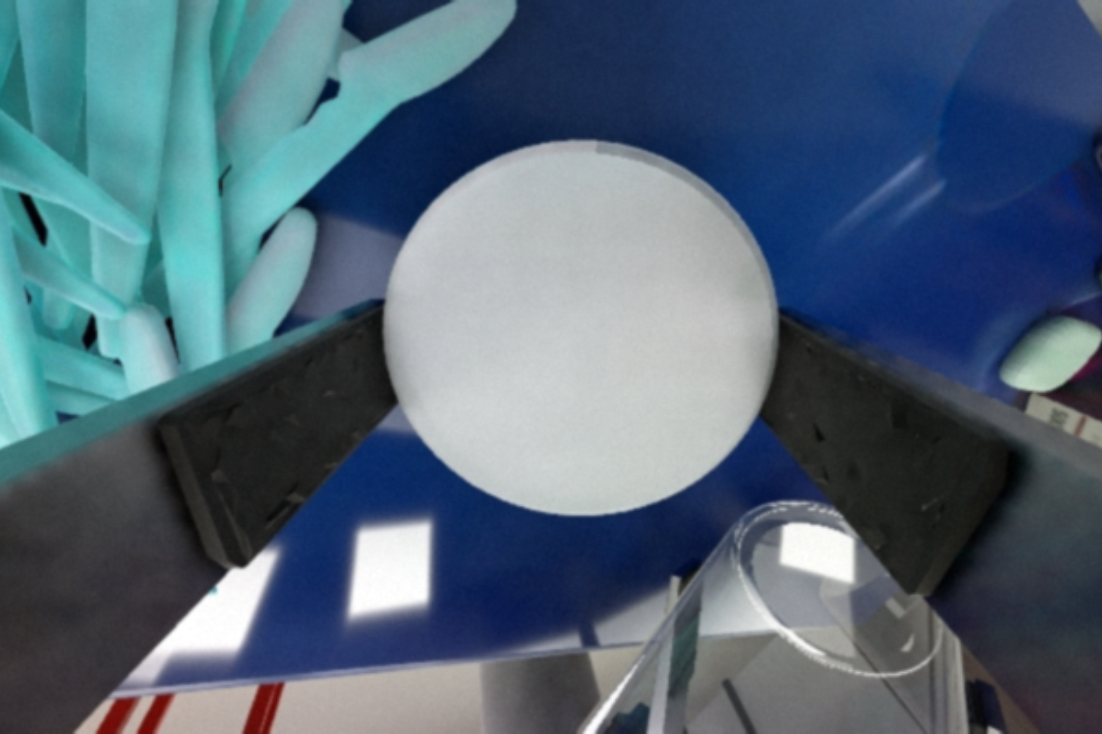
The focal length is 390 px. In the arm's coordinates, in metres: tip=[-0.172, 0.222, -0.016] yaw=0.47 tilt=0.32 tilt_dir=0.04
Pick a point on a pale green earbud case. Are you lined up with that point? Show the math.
Pale green earbud case: pixel (1045, 351)
Going straight down, the gripper lands at: (537, 285)
Offset right in the picture ~ 0.274 m
Offset up in the picture ~ -0.054 m
Picture right, in the arm's axes = (cos(yaw), sin(yaw)) = (cos(0.47), sin(0.47)) = (0.892, 0.453)
Picture up, in the arm's axes = (-sin(yaw), cos(yaw)) = (-0.453, 0.892)
Move = offset right * picture right + offset up * picture up = 0.274 * (0.892, 0.453) + (-0.054) * (-0.453, 0.892) = (0.269, 0.076) m
Goal = tip + move = (-0.172, 0.222) + (0.269, 0.076) = (0.097, 0.298) m
Distance to move = sqrt(0.269**2 + 0.076**2) = 0.280 m
Lined up (within 0.02 m)? 0.280 >= 0.02, so no
